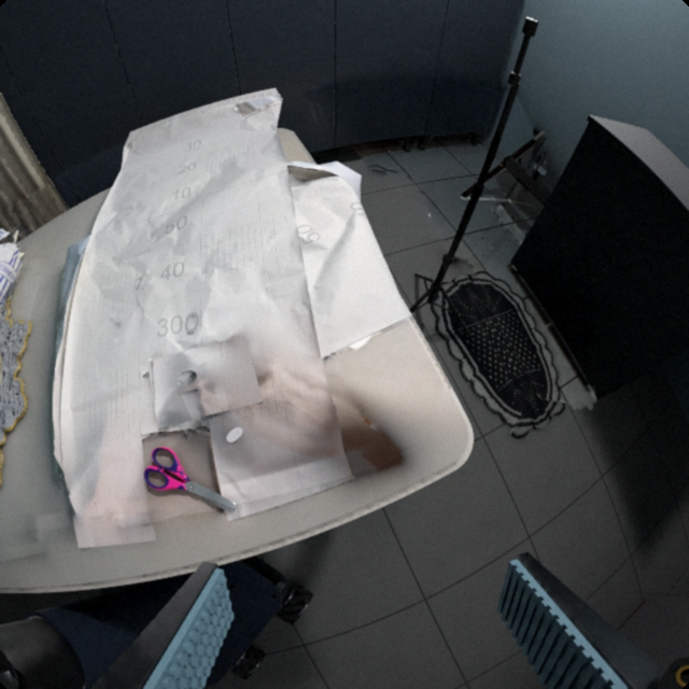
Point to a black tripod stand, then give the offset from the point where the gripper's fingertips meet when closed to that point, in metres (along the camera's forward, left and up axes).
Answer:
[432, 291], offset (1.123, -0.324, 0.279)

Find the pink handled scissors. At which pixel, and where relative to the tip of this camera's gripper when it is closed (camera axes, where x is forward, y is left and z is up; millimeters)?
(176, 483), offset (245, 208, -88)

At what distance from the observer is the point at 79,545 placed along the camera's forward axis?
28.9 cm

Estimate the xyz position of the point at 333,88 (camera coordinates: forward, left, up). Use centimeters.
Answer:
(140.2, 6.0, 135.8)

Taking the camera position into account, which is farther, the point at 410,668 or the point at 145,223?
the point at 410,668

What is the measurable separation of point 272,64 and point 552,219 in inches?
57.97

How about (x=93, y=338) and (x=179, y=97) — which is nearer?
(x=93, y=338)

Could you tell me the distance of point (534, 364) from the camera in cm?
132.0

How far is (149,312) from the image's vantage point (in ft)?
1.445

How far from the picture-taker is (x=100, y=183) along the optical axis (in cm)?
127.8

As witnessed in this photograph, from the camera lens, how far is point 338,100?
1480mm

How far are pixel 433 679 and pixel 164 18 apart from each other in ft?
9.247

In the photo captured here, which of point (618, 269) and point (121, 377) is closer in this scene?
point (121, 377)

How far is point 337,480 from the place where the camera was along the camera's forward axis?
1.164ft

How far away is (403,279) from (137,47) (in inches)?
65.04

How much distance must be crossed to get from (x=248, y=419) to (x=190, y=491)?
11.6cm

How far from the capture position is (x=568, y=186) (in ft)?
3.300

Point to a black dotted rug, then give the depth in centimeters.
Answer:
(517, 371), 130.4 centimeters

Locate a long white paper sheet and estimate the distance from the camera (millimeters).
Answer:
[181, 211], 529 millimeters

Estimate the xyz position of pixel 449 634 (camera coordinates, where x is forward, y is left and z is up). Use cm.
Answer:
(84.8, -38.5, -106.5)

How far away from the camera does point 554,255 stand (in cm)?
123.2

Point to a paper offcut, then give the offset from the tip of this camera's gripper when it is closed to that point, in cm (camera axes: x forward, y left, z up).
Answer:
(227,376), offset (31.0, 15.6, 3.8)
